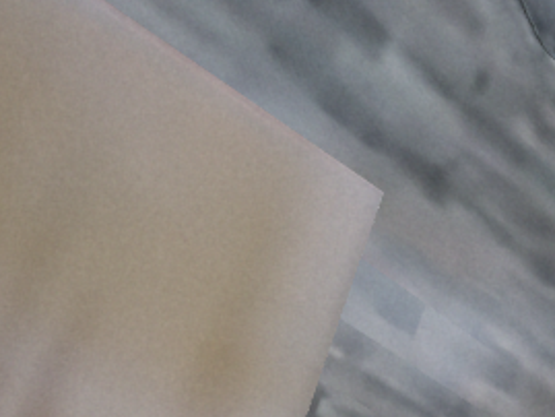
Can you tell how much farther the camera is from the surface at (x=329, y=40) than from the surface at (x=114, y=250)?
Options: 88 cm | 128 cm
128 cm
How far away from the viewer does the surface at (x=91, y=186) sit?
Options: 71 cm | 202 cm | 341 cm | 119 cm
119 cm
Tell me how far it is between the surface at (x=168, y=50) and the surface at (x=120, y=87).
Options: 17 cm | 37 cm | 4 cm | 8 cm
8 cm
Let me know whether the surface at (x=120, y=87) is farther from the camera than 50 cm.
Options: Yes | No
Yes
